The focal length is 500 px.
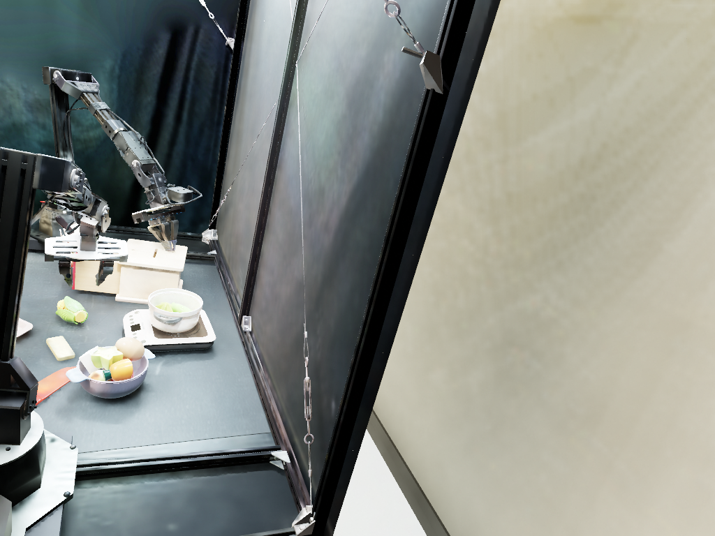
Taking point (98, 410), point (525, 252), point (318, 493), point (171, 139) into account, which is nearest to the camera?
point (318, 493)

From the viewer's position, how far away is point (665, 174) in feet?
3.553

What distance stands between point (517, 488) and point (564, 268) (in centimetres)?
63.7

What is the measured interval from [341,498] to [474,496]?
1.018 m

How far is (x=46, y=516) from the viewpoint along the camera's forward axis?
2.086 ft

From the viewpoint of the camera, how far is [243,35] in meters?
1.525

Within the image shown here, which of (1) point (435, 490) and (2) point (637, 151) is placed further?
(1) point (435, 490)

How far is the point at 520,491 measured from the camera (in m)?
1.392

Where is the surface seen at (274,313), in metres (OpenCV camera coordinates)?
(-0.176, 0.097, 1.052)

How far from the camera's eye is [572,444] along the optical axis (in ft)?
4.101

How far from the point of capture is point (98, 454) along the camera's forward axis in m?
0.797

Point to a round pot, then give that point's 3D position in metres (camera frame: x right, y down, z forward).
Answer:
(174,323), at (-0.395, 0.120, 1.073)

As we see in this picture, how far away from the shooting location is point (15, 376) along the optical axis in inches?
24.03

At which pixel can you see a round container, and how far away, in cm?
(100, 390), 87.8 cm

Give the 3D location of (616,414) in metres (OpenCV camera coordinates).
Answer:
(0.600, 0.340, 1.147)

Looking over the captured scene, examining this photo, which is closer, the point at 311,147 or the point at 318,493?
the point at 318,493

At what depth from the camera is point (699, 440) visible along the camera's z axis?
985 millimetres

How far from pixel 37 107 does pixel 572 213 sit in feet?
5.037

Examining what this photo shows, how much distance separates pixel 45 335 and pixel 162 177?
46.5 centimetres
